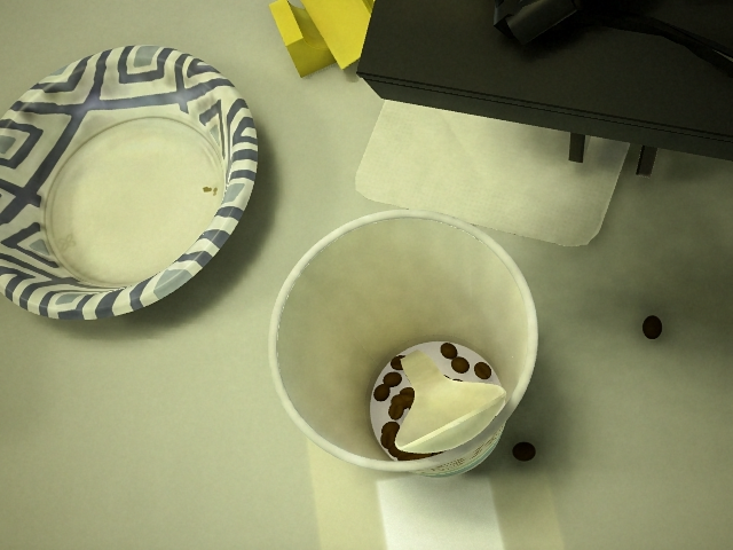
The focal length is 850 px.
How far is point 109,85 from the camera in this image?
0.451 m

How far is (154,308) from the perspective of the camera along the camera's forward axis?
426 mm

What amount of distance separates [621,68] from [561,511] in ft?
0.699

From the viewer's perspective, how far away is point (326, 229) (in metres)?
0.424

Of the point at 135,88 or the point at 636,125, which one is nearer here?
the point at 636,125

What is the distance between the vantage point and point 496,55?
21.1cm

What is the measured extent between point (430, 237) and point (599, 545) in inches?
5.95

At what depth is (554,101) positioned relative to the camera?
0.206m

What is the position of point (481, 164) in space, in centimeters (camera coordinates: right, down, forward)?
(5.7, -5.5, 41.9)

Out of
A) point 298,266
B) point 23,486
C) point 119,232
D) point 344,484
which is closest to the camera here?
point 298,266

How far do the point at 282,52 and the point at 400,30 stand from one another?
0.872 feet

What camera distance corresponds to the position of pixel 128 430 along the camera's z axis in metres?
0.405

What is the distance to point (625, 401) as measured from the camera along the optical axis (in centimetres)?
36.5

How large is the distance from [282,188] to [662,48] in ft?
0.866

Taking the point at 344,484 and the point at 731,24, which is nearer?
the point at 731,24

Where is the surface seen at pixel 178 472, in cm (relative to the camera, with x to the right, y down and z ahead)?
(-8.7, 9.2, 39.2)

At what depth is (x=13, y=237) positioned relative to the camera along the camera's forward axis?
1.406 feet
